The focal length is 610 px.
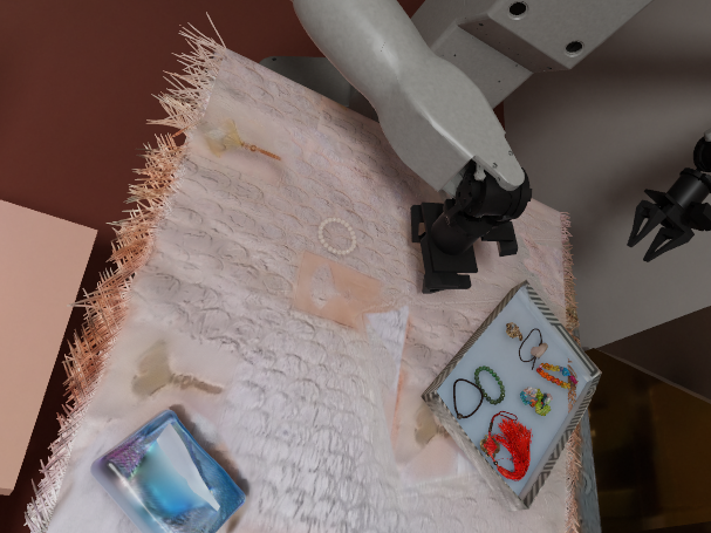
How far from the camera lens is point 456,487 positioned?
87.2cm

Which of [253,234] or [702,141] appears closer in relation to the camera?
[253,234]

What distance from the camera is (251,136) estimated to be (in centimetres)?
94.0

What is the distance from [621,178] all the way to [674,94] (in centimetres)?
30.0

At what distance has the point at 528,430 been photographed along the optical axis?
98.0 centimetres

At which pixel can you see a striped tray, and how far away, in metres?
(490, 341), 1.023 metres

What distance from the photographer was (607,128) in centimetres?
210.9

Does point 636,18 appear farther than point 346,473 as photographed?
Yes

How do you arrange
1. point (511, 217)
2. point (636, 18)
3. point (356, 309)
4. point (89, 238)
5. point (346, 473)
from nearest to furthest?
1. point (511, 217)
2. point (346, 473)
3. point (356, 309)
4. point (89, 238)
5. point (636, 18)

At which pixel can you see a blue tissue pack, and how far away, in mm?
(180, 500), 629 mm

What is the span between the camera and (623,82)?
6.914 ft

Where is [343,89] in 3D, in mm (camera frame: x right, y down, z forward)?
(-25, -433, 1514)

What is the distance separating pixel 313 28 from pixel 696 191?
2.332ft

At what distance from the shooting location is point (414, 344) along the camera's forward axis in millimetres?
938

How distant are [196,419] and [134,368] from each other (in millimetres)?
92

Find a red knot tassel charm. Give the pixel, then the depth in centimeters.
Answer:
(523,437), 95.4 centimeters

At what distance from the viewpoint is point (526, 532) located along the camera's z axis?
2.961 feet

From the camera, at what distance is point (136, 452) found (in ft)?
2.055

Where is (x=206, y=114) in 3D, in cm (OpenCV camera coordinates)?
(-21.4, -22.1, 91.4)

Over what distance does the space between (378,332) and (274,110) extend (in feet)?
1.271
